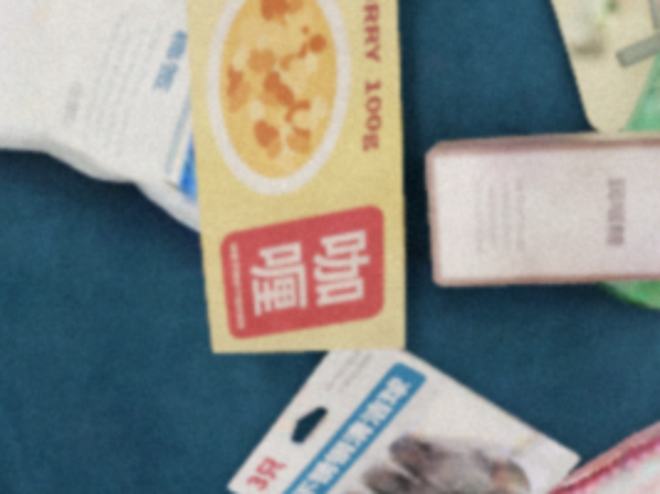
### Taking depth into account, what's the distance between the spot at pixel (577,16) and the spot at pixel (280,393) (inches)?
9.2

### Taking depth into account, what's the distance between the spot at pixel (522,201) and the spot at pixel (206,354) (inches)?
6.7

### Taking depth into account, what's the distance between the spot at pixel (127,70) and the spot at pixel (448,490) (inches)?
10.3

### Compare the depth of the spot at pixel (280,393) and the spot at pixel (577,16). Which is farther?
spot at pixel (280,393)

